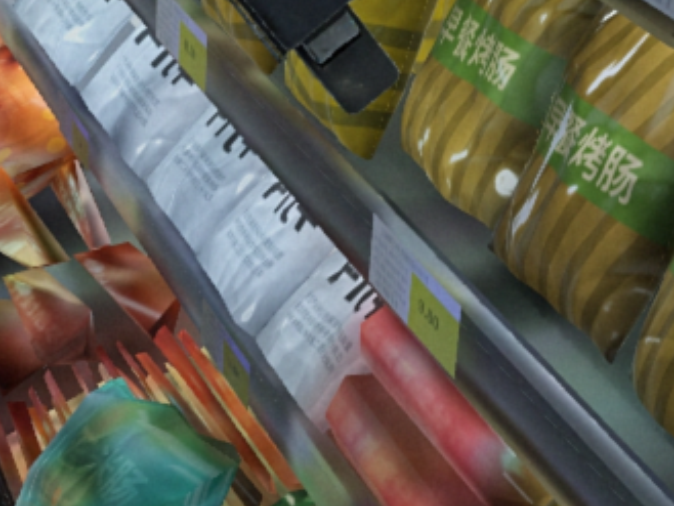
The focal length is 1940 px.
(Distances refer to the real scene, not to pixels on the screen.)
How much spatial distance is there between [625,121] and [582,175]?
0.090 ft

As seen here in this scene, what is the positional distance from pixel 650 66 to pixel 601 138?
0.033 m

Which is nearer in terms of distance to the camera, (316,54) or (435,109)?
(316,54)

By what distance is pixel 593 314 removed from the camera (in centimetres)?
75.5

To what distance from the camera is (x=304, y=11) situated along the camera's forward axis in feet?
1.859

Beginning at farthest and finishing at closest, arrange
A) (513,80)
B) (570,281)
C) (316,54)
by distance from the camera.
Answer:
1. (513,80)
2. (570,281)
3. (316,54)

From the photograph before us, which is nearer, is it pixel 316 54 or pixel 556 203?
pixel 316 54

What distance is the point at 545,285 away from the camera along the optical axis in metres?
0.788

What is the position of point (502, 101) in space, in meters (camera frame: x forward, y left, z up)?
(0.832, -0.071, 0.065)

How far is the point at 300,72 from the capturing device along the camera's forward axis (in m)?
0.964

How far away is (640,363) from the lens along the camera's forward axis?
2.377 feet

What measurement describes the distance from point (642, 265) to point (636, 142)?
0.047 m

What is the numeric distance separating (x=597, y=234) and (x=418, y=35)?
0.183 meters

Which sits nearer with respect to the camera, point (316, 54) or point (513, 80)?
point (316, 54)

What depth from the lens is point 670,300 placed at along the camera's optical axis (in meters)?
0.708

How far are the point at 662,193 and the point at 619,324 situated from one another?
5.3 centimetres

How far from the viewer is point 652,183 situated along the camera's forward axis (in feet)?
2.422

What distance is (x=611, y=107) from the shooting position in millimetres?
762

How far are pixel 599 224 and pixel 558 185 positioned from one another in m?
0.028

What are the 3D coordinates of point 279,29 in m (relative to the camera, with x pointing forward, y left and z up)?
(0.567, 0.017, 0.065)

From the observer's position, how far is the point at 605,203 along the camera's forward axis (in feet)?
2.470

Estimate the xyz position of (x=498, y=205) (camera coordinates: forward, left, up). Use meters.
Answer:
(0.838, -0.070, 0.020)

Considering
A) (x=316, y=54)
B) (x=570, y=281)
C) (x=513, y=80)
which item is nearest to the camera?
(x=316, y=54)
